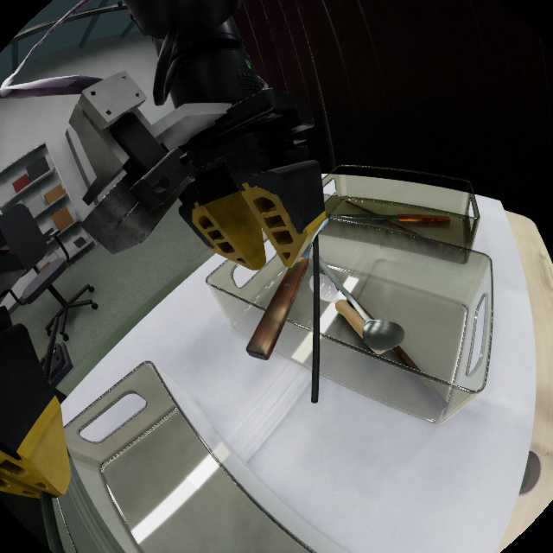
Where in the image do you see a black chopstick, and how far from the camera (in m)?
(316, 333), 0.160 m

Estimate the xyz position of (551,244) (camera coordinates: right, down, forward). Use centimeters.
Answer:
(166.9, -19.7, 79.0)

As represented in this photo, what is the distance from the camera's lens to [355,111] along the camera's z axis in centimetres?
126.3

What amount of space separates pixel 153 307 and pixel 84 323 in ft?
2.266

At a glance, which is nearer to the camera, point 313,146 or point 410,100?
point 410,100

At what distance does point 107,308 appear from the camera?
1.497 m

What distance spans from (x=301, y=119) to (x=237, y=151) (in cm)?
3.7

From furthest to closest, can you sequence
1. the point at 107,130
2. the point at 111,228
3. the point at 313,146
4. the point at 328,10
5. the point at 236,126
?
the point at 313,146
the point at 328,10
the point at 236,126
the point at 111,228
the point at 107,130

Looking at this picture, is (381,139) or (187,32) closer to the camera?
(187,32)

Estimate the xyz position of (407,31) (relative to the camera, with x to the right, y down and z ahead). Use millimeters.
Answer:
(651, -1218, 645)

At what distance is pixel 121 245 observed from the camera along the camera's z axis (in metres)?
0.087

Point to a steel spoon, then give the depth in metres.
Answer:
(384, 340), 0.200 metres

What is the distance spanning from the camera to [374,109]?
1.132 metres

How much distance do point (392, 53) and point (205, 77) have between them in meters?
1.414

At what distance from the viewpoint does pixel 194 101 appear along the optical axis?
104 mm

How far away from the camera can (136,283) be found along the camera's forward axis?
5.449ft

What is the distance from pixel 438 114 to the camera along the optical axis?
0.882 metres

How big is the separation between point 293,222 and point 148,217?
7.3 centimetres

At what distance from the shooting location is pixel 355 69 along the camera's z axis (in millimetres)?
1028

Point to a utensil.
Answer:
[351, 314]
